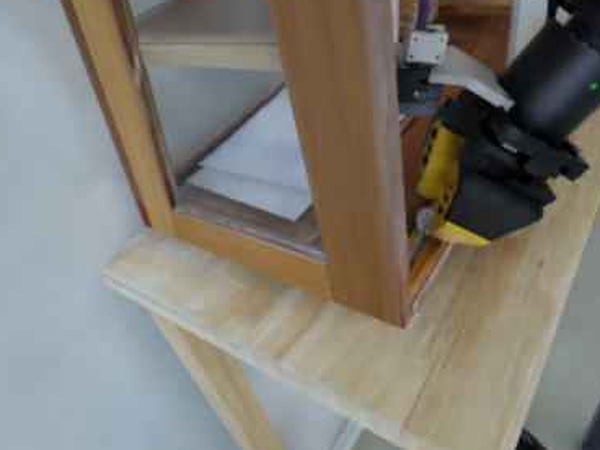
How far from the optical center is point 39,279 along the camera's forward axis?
1.328ft

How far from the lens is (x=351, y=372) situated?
30.6 cm

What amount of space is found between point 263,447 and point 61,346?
395mm

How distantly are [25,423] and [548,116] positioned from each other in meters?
0.519

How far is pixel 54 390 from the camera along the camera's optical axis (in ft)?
1.456

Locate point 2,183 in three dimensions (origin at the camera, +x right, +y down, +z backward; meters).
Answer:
(-0.252, -0.035, -0.360)

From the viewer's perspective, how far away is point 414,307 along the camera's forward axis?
32.9cm

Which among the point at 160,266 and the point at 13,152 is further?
the point at 160,266

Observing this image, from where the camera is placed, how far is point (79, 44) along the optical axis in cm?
32.9

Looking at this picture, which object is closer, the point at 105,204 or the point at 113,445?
the point at 105,204

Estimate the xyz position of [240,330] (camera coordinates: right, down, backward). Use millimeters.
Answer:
(-48, 84, -351)

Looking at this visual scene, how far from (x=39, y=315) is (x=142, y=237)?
0.412ft

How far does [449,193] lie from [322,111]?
0.366 ft

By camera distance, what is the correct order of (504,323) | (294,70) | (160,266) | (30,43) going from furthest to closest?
(160,266), (30,43), (504,323), (294,70)

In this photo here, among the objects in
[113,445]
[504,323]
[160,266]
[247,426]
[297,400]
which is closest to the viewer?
[504,323]

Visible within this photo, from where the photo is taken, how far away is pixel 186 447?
65.0cm

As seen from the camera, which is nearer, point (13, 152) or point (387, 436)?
point (387, 436)

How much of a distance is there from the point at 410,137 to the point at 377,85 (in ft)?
0.924

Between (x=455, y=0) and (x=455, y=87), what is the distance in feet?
0.809

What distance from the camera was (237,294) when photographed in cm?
38.2

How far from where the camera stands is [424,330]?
321 mm

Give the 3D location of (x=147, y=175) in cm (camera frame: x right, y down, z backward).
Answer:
(-14.2, -4.6, -40.4)

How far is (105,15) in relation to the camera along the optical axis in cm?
28.9
